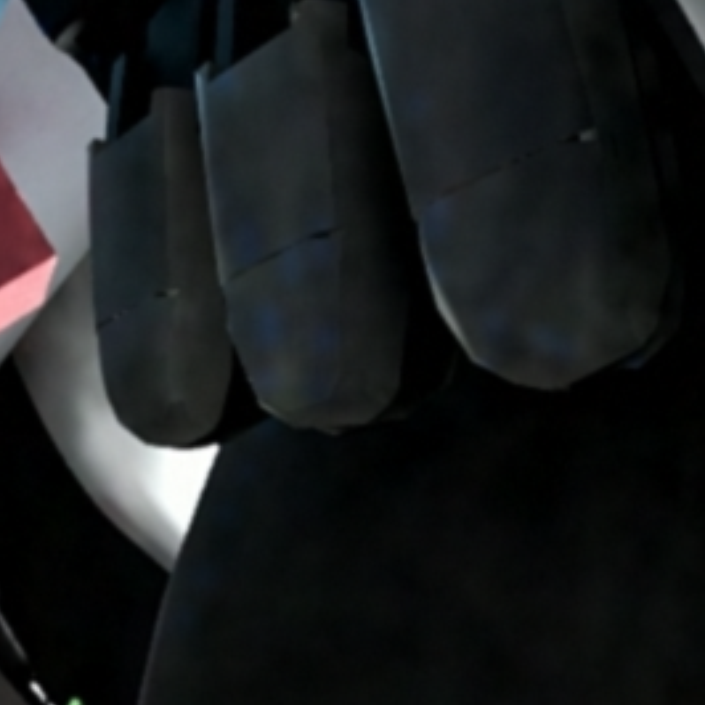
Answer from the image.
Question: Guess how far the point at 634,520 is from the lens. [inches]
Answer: about 2.4 inches

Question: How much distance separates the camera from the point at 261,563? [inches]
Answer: about 3.5 inches

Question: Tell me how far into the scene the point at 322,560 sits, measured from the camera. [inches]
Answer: about 3.3 inches

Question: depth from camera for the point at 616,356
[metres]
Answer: about 0.043 metres

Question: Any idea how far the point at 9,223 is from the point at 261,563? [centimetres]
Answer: about 20.4 centimetres

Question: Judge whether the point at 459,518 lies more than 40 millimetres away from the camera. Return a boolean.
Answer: true

